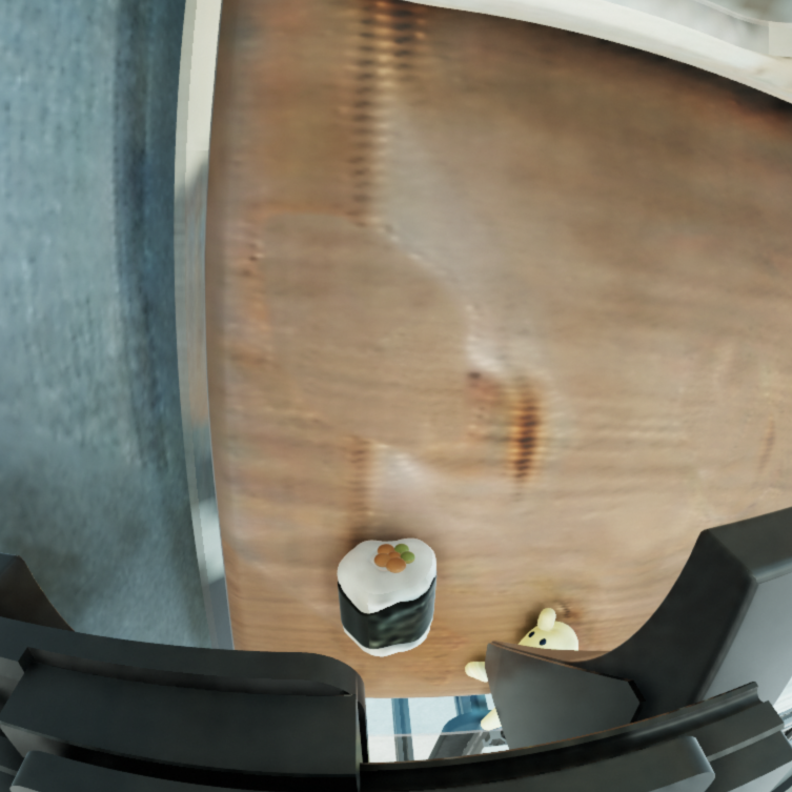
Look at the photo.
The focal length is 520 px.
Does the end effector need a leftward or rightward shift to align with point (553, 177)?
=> Looks like right.
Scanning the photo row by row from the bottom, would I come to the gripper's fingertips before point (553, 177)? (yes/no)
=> Yes.
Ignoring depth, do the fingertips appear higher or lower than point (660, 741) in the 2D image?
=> In the 2D image, the fingertips appear higher than point (660, 741).
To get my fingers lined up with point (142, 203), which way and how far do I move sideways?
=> Roughly 7.2 centimetres left.
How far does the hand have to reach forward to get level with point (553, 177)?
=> Approx. 3.1 centimetres.
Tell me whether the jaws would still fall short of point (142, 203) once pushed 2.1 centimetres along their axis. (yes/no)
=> Yes
